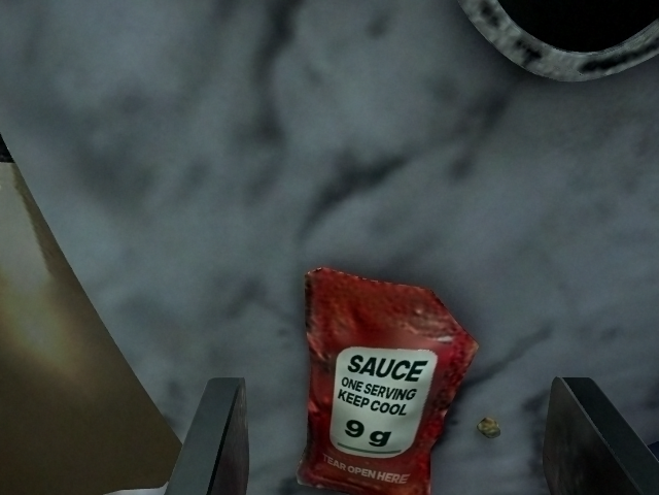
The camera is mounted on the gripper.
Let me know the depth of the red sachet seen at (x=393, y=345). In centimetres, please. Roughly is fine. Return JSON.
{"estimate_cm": 14}
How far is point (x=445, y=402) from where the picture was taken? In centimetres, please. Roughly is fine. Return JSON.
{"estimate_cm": 15}
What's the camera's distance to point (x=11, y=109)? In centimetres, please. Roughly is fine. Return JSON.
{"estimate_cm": 12}
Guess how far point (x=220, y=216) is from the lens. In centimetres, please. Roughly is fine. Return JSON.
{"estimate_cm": 13}
